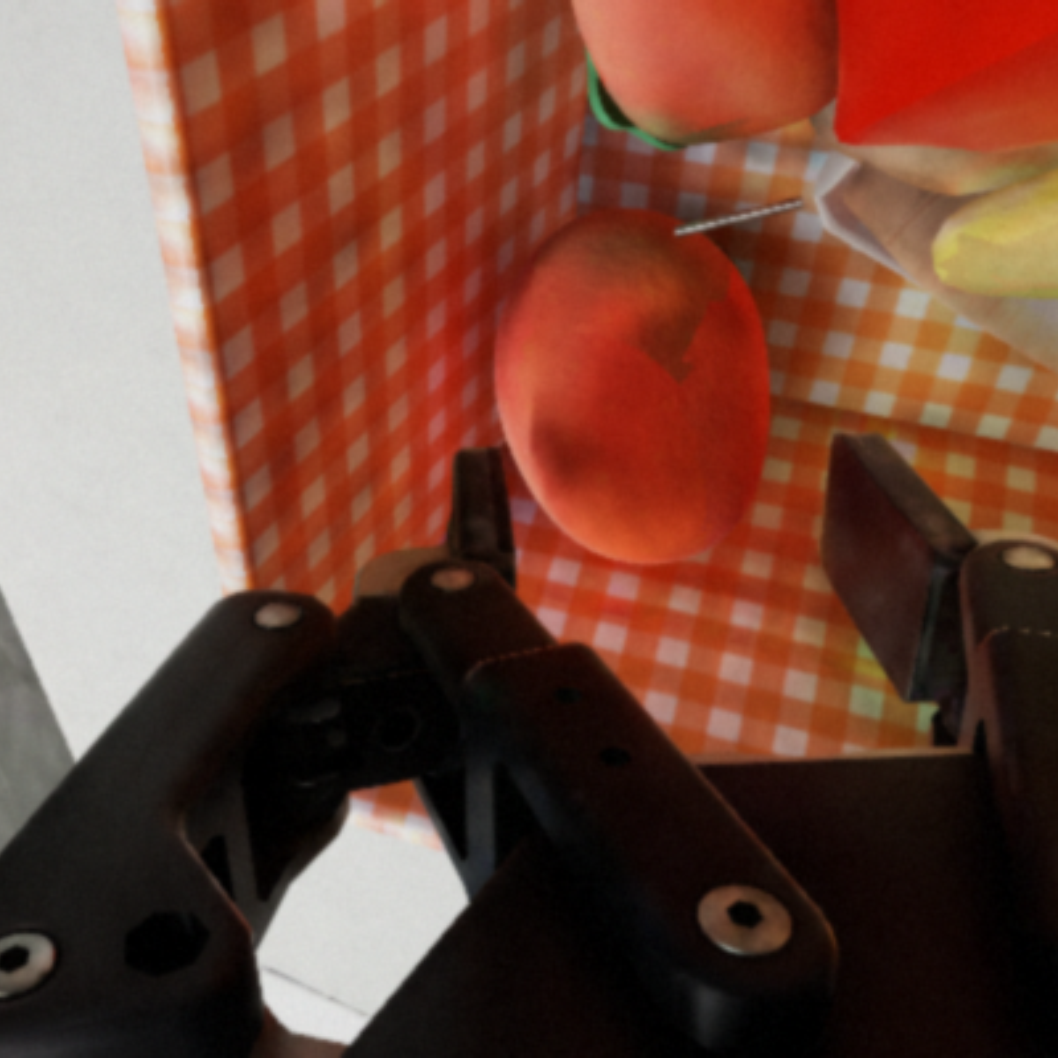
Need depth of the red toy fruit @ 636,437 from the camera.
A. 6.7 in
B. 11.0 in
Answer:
A
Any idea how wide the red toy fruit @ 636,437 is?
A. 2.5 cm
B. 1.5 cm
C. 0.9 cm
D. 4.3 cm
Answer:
D
